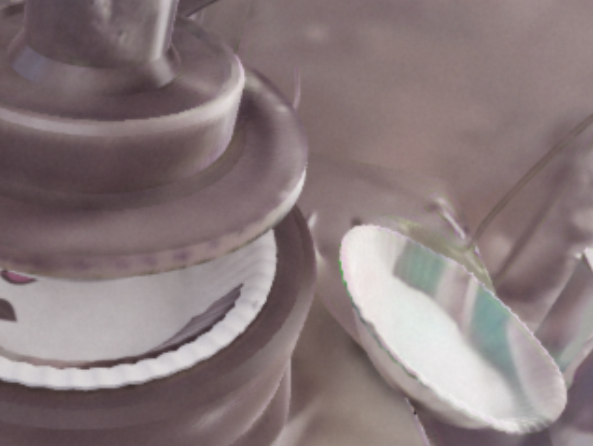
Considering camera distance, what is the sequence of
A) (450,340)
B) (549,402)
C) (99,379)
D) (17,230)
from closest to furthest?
(17,230) < (99,379) < (549,402) < (450,340)

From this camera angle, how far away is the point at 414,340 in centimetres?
40.9

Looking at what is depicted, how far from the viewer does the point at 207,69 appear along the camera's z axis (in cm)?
23.4

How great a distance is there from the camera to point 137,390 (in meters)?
0.214

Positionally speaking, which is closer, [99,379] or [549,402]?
[99,379]

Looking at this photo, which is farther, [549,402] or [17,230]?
[549,402]

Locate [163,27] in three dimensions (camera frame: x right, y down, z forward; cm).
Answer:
(-4.2, -6.2, 20.8)

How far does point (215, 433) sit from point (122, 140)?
0.113 m

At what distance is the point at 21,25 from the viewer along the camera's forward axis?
0.753ft

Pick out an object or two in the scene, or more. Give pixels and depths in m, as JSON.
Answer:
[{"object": "press ram", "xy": [21, 99], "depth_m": 0.192}]

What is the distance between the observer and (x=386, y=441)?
1.077 ft

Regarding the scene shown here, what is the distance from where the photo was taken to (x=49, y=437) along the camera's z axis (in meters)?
0.199

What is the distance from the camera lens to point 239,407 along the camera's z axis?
241mm

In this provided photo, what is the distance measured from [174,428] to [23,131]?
4.21 inches

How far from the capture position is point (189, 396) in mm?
219

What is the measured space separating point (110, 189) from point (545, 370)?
324 mm

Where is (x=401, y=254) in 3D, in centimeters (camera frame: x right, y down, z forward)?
(7.1, 2.1, 45.9)
